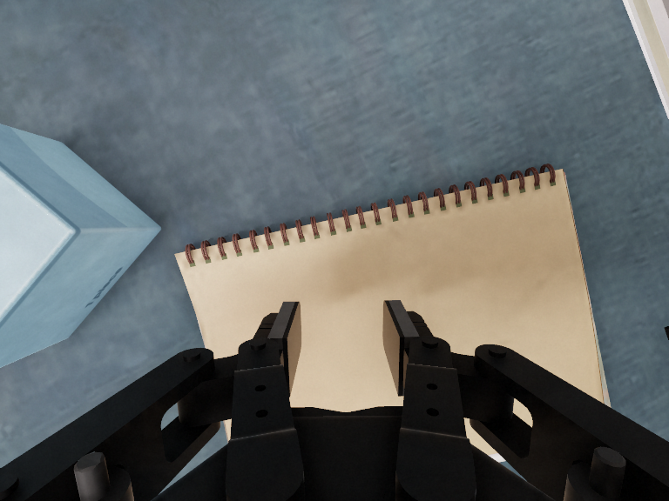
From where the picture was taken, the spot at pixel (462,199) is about 19.2cm away.
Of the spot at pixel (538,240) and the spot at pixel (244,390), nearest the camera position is the spot at pixel (244,390).
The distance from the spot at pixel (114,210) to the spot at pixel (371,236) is 12.4cm.
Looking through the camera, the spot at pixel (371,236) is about 19.3cm away.
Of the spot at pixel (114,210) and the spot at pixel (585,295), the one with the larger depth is the spot at pixel (585,295).
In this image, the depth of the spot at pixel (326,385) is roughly 19.9cm.
